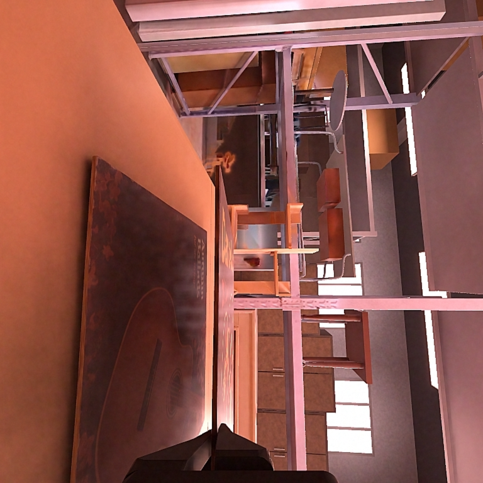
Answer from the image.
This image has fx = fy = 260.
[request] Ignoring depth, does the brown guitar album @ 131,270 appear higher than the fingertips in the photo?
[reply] Yes.
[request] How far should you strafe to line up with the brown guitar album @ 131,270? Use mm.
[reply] Close to 69 mm left.
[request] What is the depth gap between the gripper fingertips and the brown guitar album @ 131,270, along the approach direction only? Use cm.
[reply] 3 cm.
